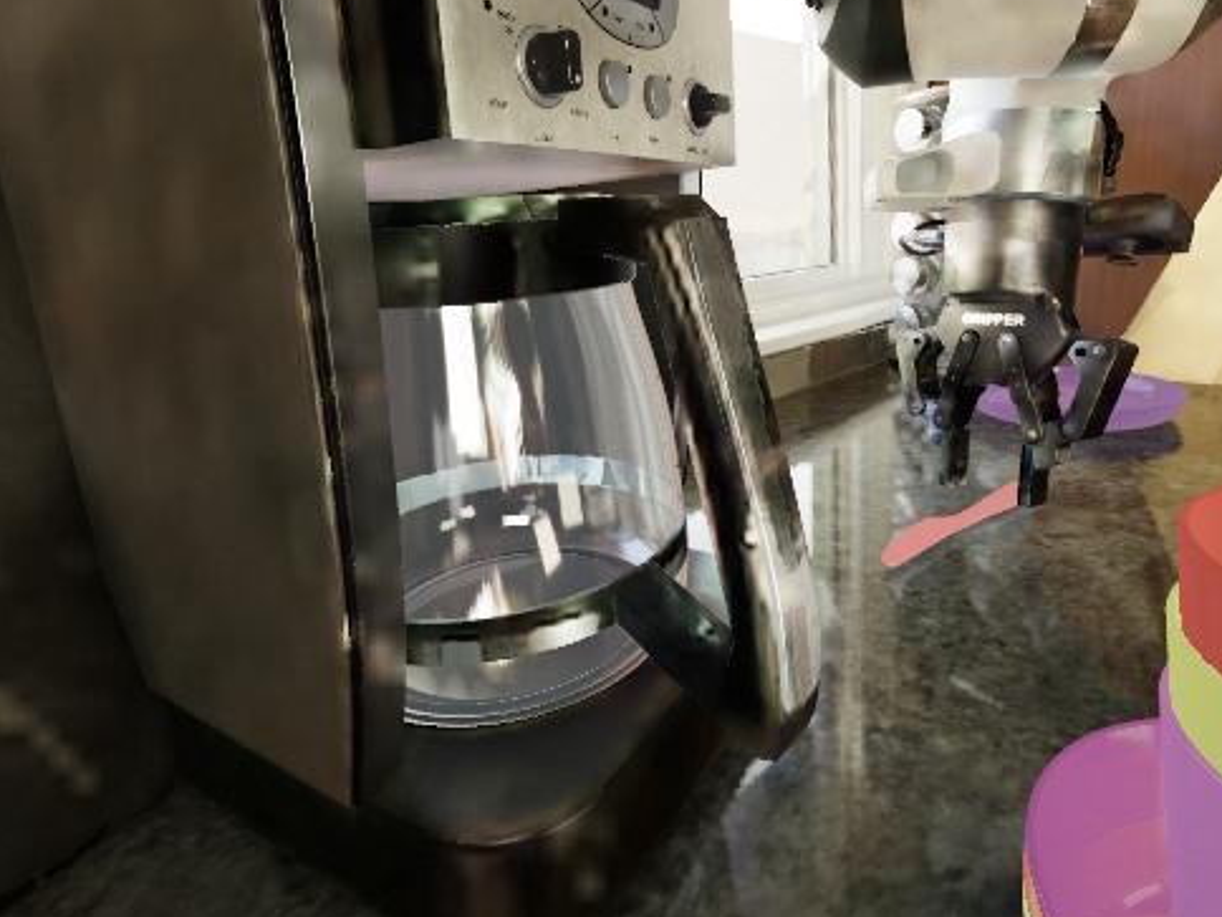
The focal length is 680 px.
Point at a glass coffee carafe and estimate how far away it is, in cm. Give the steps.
Pixel: (498, 551)
Edge pixels: (579, 197), (613, 684)
Size in the image = sqrt((613 - 579)^2 + (684 - 197)^2) = 488 px
True size ≈ 16.4 cm
Depth = focal length * true size / size in the image = 680 * 16.4 / 488 = 22.9 cm
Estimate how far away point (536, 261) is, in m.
0.214
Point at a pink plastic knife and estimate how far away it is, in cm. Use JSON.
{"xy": [915, 536], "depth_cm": 41.7}
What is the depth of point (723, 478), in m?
0.186
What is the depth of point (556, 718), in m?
0.237
